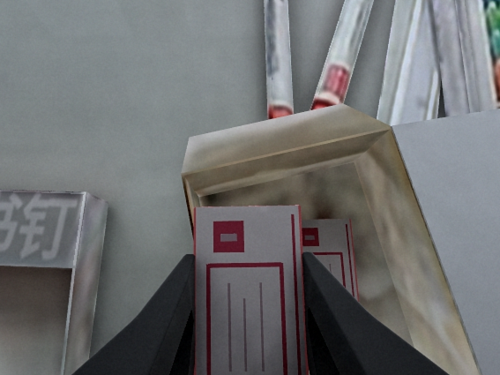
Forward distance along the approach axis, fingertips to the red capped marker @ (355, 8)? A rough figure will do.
approximately 14 centimeters
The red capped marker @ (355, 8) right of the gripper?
yes
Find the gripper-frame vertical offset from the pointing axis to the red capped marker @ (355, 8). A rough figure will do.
up: 5 centimeters
